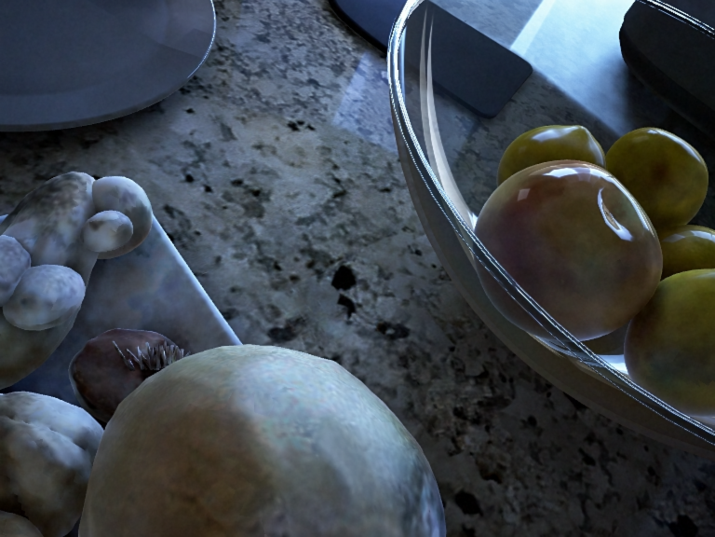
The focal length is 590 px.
The image puts the spot at pixel [33, 16] at a depth of 313 mm.
The image puts the spot at pixel [29, 27] at a depth of 308 mm.
The image puts the spot at pixel [567, 522] at a depth of 251 mm.
The image puts the spot at pixel [0, 55] at a depth of 290 mm.
The image puts the spot at pixel [88, 182] at a depth of 213 mm.
The image puts the spot at pixel [7, 247] at a depth of 186 mm.
The spot at pixel [165, 201] is at a depth of 282 mm.
